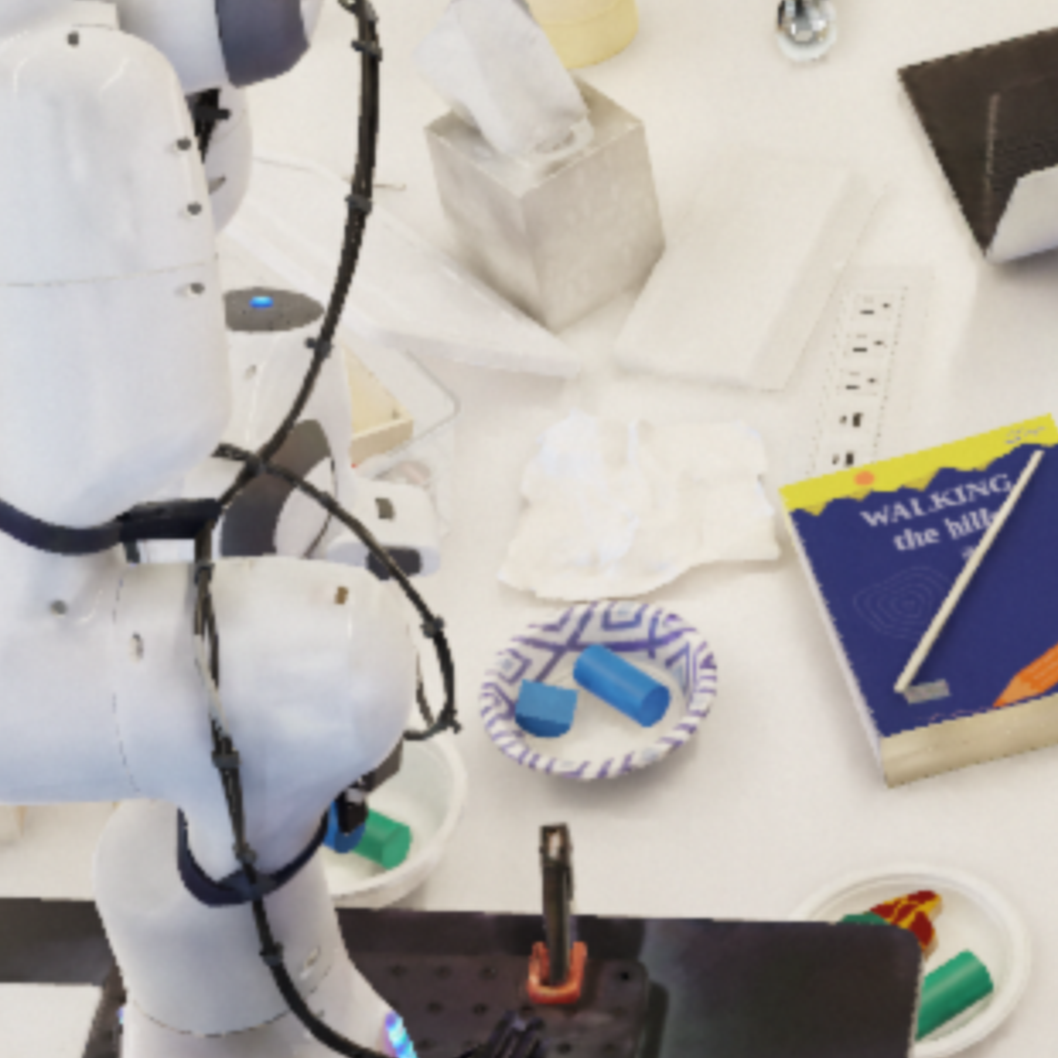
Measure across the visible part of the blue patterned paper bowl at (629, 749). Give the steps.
Physical size ≈ 14.9 cm
Opposite edges: (481, 689), (716, 689)
Size in the image = 716 − 481 = 235 px
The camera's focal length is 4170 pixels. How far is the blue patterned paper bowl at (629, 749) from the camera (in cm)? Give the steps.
Depth = focal length × physical size ÷ size in the image = 4170 × 14.9 ÷ 235 = 264.4 cm
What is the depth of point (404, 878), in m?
2.482
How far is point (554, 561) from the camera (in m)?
2.733
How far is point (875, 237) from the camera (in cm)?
292.4
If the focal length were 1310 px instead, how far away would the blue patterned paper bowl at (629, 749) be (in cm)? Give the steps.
Depth = focal length × physical size ÷ size in the image = 1310 × 14.9 ÷ 235 = 83.1 cm
